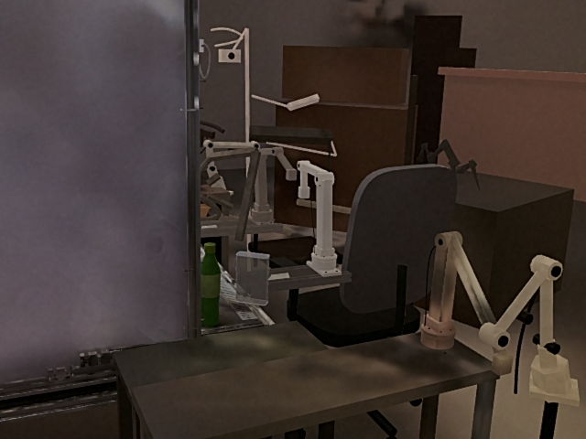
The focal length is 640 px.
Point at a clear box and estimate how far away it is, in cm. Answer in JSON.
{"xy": [251, 275], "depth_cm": 187.2}
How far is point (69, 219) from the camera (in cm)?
148.0
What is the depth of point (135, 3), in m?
1.412
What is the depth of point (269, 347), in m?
1.630
